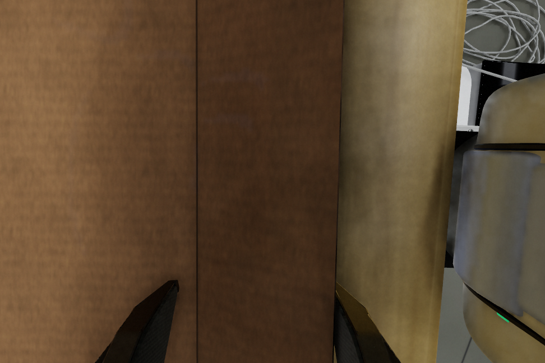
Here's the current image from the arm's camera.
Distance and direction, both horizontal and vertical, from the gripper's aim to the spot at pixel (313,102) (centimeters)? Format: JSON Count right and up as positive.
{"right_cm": 2.1, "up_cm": 7.0}
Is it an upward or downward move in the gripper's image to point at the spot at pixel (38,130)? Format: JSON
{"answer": "up"}
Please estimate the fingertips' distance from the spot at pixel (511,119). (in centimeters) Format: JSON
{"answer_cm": 11.5}
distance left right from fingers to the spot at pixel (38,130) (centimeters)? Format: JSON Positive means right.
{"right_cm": -8.9}
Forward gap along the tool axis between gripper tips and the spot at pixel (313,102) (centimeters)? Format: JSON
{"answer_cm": 1.6}
